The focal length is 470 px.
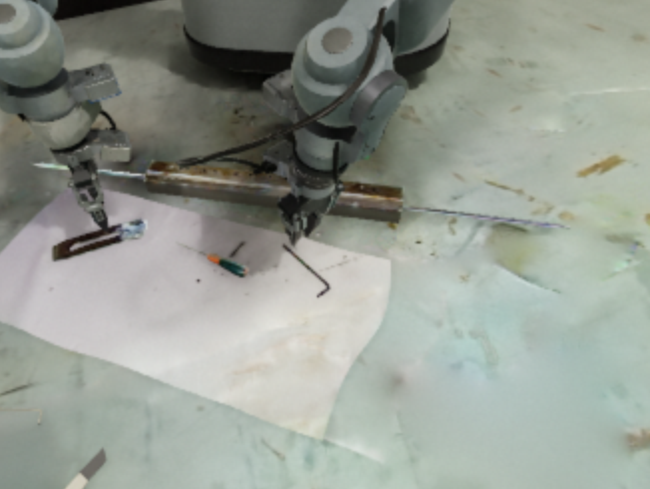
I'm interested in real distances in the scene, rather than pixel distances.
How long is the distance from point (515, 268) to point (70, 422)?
2.136 ft

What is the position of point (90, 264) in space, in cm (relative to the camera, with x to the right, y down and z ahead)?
(-38.4, 3.2, 71.7)

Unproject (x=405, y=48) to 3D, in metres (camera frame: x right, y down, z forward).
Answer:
(0.075, -0.198, 0.493)

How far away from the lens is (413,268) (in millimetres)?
744

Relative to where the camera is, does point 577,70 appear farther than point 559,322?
Yes

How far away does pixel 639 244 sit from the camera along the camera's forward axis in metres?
0.791

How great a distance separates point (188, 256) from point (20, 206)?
0.360 meters

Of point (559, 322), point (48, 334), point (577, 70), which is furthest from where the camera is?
point (577, 70)

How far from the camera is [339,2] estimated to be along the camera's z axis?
0.871 meters

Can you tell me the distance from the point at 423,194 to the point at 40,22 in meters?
0.625

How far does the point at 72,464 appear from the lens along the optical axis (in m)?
0.529

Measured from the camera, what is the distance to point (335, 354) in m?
0.641

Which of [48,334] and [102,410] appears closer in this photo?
[102,410]

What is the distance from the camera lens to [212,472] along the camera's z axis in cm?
53.8

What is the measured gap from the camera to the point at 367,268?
2.416ft

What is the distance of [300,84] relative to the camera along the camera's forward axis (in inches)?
16.96

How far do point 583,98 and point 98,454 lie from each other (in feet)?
3.518
